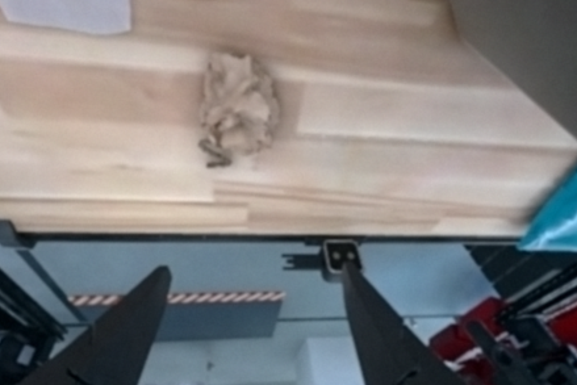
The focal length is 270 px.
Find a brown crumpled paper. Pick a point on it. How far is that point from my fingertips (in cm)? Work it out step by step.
Where the fingertips would meet: at (253, 270), depth: about 12.3 cm
Brown crumpled paper: at (245, 100), depth: about 17.3 cm
Forward = object depth - fingertip depth = 17.3 - 12.3 = 5.0 cm
Right of the fingertips: about -0.9 cm
Down from the fingertips: about -9.5 cm
Straight-line distance = sqrt(forward^2 + right^2 + down^2) = sqrt(5.0^2 + (-0.9)^2 + (-9.5)^2) = 10.8 cm
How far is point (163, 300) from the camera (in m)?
0.115
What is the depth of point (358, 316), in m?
0.103
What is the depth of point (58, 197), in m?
0.266
